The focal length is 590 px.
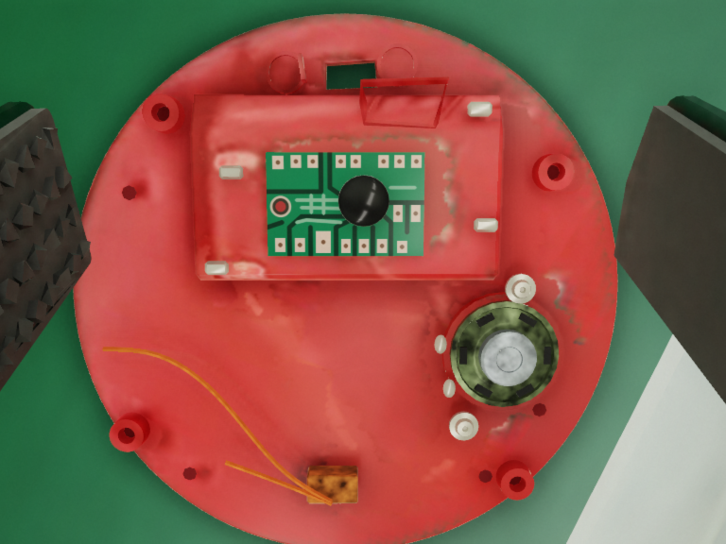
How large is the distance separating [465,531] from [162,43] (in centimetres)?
14.1

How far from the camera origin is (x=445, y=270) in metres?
0.123

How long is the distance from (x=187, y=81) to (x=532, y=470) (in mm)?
122

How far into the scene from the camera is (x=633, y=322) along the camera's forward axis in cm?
14.5

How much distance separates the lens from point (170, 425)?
0.462ft

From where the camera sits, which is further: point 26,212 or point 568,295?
point 568,295

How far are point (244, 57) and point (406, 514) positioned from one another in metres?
0.114

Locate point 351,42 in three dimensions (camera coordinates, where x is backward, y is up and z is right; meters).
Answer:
(-0.130, 0.051, -0.003)

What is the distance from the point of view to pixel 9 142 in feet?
0.233

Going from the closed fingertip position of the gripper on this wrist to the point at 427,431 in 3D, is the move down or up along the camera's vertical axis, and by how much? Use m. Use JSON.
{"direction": "down", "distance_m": 0.051}

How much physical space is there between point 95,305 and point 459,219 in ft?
0.282

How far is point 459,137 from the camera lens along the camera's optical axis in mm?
120

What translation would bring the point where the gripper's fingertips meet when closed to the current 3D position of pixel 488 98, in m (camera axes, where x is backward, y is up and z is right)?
(-0.035, 0.023, 0.028)

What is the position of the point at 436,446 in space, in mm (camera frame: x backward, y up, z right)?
(-143, -42, 18)

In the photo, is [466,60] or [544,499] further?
[544,499]

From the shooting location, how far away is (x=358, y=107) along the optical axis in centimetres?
12.2

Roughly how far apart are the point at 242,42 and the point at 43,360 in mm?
91

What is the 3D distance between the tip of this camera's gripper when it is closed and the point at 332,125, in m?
0.036

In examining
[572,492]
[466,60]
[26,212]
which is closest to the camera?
[26,212]

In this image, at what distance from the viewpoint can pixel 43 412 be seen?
14.6cm

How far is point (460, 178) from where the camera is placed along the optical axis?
0.121 metres

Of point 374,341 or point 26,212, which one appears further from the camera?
point 374,341

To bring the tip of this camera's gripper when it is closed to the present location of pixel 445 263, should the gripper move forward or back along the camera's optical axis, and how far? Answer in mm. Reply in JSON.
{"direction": "forward", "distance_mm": 35}

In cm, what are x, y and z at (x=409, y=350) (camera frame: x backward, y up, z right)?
(-13.9, -1.9, 1.1)

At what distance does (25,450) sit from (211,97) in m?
0.100

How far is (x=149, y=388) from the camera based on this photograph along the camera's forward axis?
0.458 ft

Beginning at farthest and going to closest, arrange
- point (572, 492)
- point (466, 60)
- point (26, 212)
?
point (572, 492) > point (466, 60) > point (26, 212)
